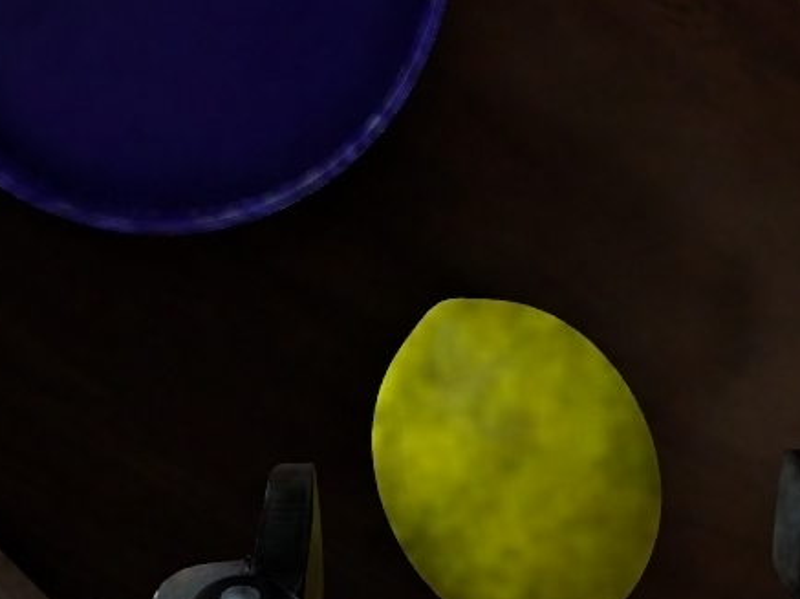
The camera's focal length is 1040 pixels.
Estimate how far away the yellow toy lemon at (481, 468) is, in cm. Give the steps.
Real span ≈ 4.5 cm
Endpoints: (375, 468), (659, 468)
Span in pixels = 659 − 375 = 284 px
Depth = focal length × real span ÷ span in pixels = 1040 × 4.5 ÷ 284 = 16.5 cm
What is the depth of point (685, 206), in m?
0.187
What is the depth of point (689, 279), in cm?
19.1
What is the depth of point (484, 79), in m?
0.179
